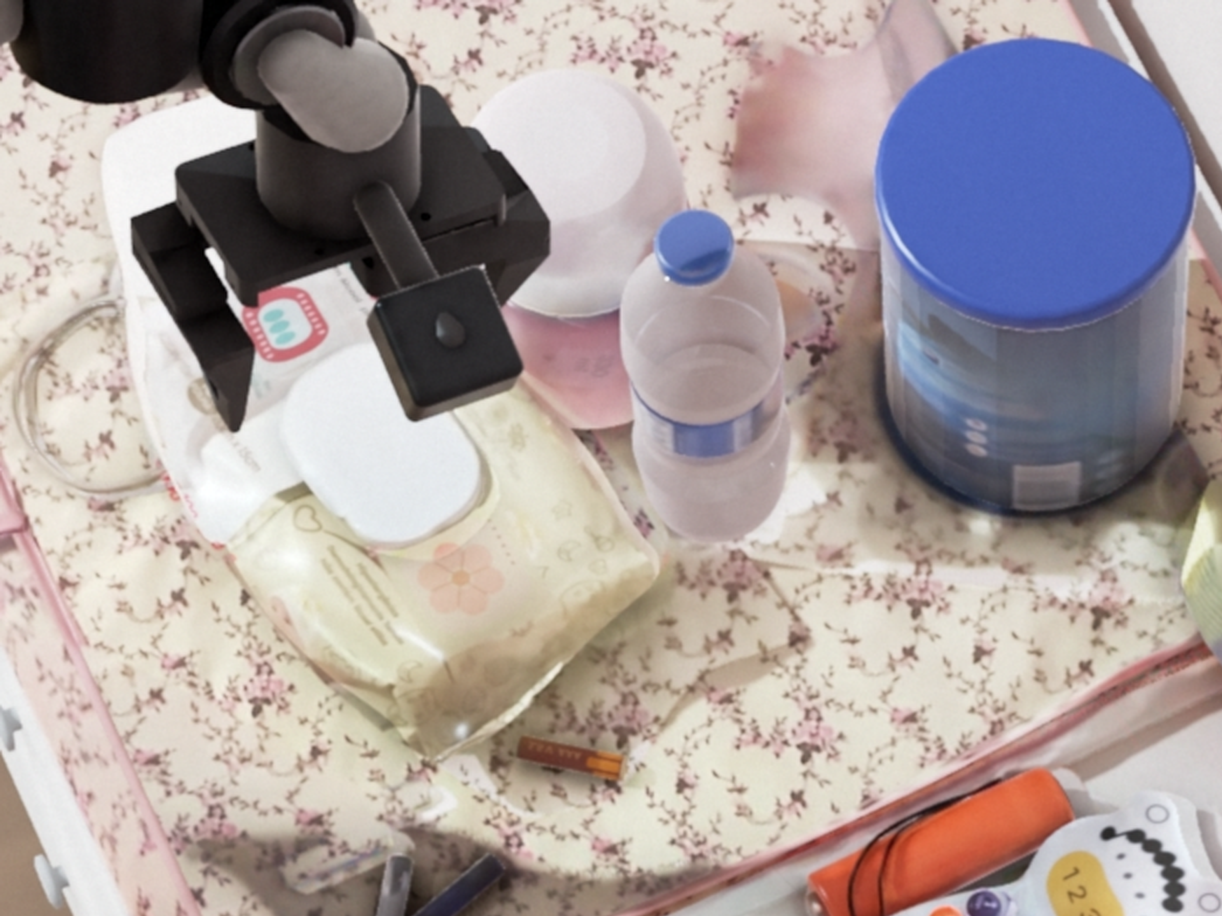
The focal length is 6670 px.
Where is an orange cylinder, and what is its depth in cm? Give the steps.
Location: (999, 820)
Opposite edges: (810, 914), (1062, 788)
Apparent span = sqrt((1062 - 810)^2 + (914 - 788)^2) = 282 px
Physical span: about 11.1 cm
Depth = focal length * physical span / apparent span = 6670 * 11.1 / 282 = 262.5 cm
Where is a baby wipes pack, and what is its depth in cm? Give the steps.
Location: (387, 520)
Opposite edges: (292, 389), (560, 669)
Apparent span = sqrt((560 - 292)^2 + (669 - 389)^2) = 388 px
Physical span: about 15.6 cm
Depth = focal length * physical span / apparent span = 6670 * 15.6 / 388 = 268.2 cm
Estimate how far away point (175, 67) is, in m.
2.215
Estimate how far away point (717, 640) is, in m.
2.646
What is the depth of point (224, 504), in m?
2.622
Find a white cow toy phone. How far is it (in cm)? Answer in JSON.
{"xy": [1100, 906], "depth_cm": 256.0}
